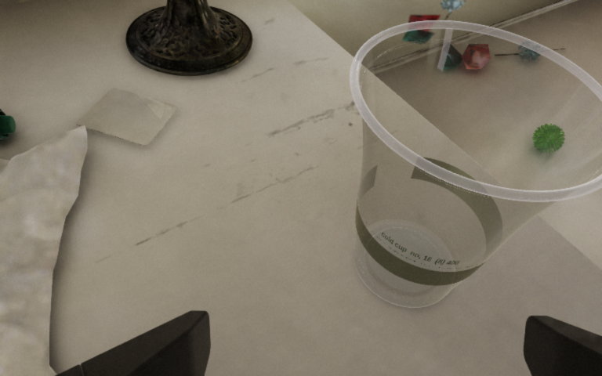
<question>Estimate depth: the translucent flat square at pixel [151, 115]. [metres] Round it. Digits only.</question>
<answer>0.29</answer>
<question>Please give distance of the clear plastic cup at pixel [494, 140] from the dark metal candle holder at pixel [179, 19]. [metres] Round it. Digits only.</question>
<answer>0.23</answer>
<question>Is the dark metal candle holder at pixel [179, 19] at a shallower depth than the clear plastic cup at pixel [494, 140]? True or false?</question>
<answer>false</answer>
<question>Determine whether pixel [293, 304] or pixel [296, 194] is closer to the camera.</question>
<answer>pixel [293, 304]</answer>
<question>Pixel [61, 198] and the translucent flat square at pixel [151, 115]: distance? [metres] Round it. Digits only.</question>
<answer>0.08</answer>
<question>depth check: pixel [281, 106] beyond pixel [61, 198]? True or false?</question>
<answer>true</answer>
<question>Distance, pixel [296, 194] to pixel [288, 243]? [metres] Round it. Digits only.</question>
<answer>0.03</answer>
